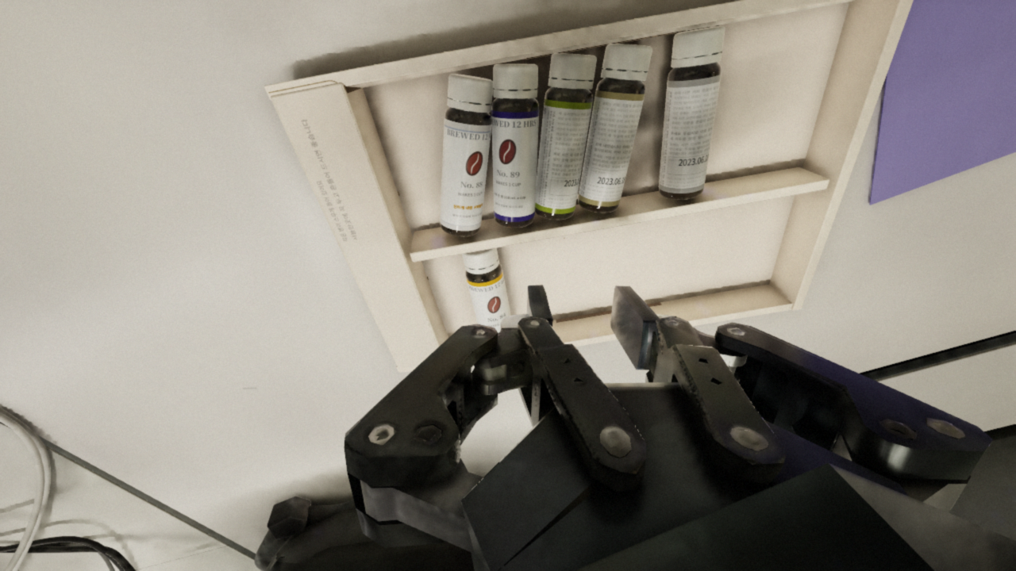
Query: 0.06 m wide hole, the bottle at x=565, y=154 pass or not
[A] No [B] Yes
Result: B
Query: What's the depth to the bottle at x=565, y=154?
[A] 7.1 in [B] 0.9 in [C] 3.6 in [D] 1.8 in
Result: A
